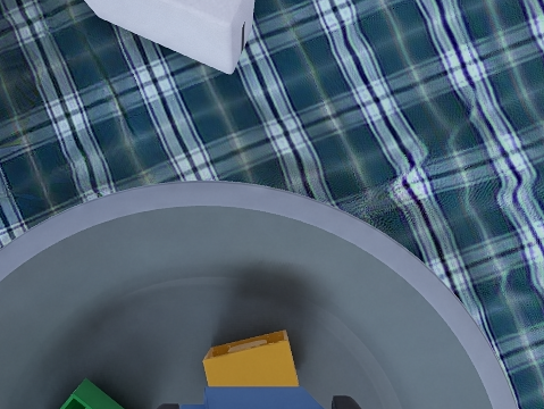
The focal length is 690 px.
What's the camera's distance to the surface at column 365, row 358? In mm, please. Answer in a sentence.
The distance from the camera to the surface at column 365, row 358 comes out to 275 mm.
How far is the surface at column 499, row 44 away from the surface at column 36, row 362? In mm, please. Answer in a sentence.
The surface at column 36, row 362 lies at a distance from the surface at column 499, row 44 of about 223 mm.
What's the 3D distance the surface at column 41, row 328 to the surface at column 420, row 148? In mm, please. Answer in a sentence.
The surface at column 420, row 148 lies at a distance from the surface at column 41, row 328 of about 163 mm.
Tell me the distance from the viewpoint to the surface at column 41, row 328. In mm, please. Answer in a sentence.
From where the picture was taken, the surface at column 41, row 328 is about 262 mm away.
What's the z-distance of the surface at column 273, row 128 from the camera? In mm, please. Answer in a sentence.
In camera coordinates, the surface at column 273, row 128 has a depth of 270 mm.
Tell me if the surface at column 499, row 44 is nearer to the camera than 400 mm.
yes
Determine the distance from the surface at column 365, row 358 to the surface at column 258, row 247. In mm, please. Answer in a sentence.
Measured point to point, the surface at column 365, row 358 and the surface at column 258, row 247 are 65 mm apart.
